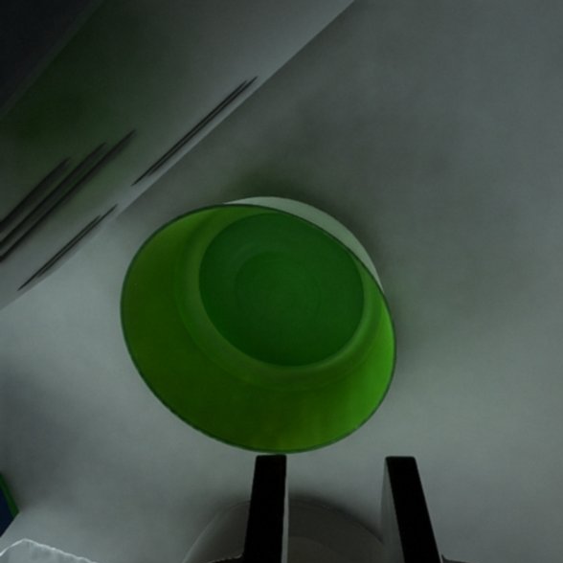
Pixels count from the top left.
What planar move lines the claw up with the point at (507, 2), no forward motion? 3 inches to the right and 4 inches up should do it.
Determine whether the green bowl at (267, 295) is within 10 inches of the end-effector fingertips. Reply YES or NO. YES
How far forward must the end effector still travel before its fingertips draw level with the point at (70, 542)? It's 7 inches.
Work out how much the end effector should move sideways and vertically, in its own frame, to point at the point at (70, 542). The sideways and vertical offset from the gripper's axis to the point at (70, 542) is 7 inches to the left and 10 inches down.
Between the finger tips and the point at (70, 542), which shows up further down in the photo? The point at (70, 542) is further down in the photo.
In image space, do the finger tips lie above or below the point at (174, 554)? In the picture, the finger tips are above the point at (174, 554).
